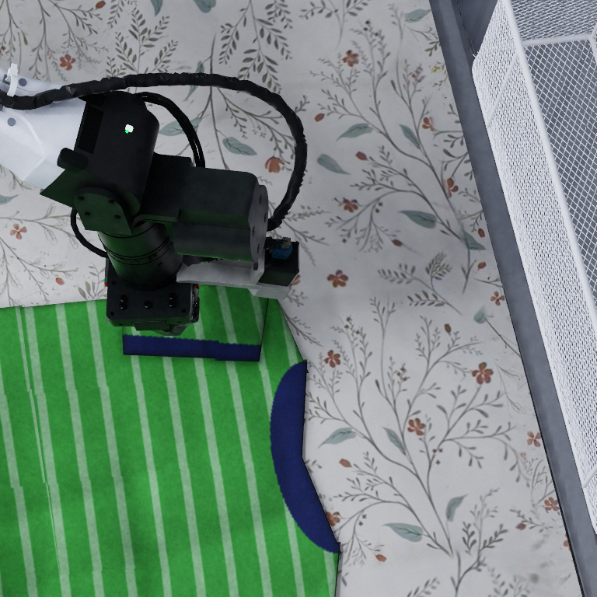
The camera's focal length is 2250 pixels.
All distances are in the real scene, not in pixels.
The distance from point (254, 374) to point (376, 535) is 0.5 feet.
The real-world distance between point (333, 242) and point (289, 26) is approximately 0.7 feet.
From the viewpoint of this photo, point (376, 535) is 5.9 feet away.
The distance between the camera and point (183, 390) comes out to 6.0 feet.
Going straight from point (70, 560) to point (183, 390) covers 0.6 feet.
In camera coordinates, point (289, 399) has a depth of 6.1 feet.
